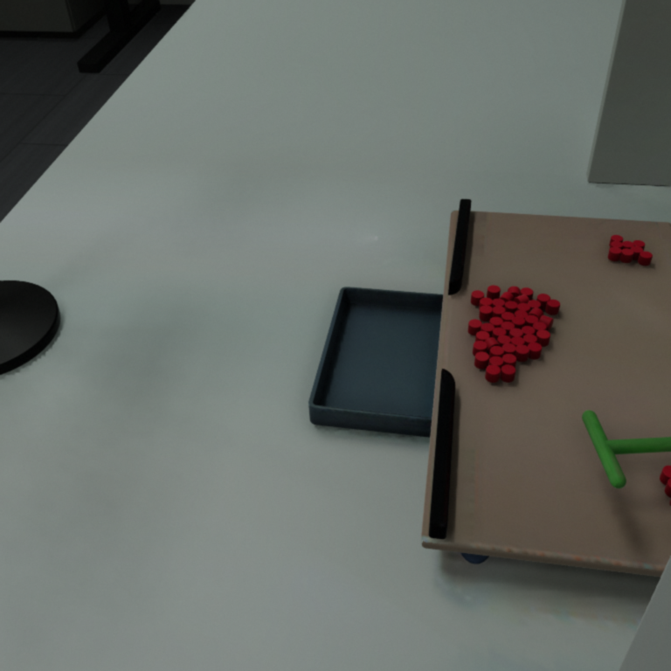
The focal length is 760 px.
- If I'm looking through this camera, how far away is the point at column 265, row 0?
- 29.7 in
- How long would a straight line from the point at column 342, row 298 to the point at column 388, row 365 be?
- 1.8 in
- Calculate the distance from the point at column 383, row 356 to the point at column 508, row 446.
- 3.3 in
